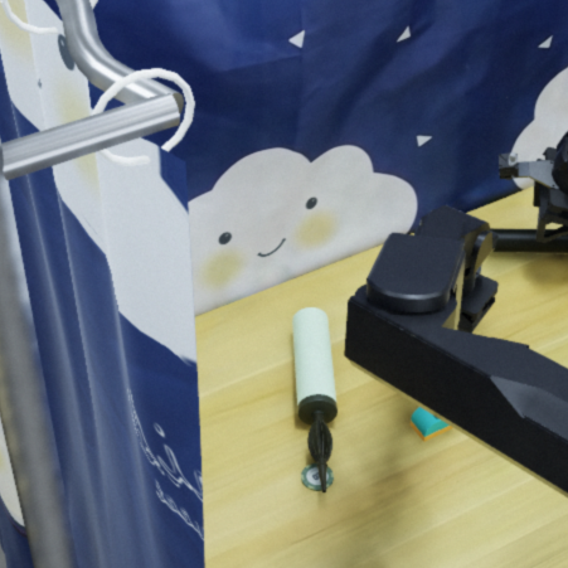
range pixel (222, 194) to pixel (102, 515) (m) = 0.58
estimated depth of pixel (67, 334) (m) = 1.06
pixel (437, 528) or pixel (484, 147) farther away = pixel (484, 147)
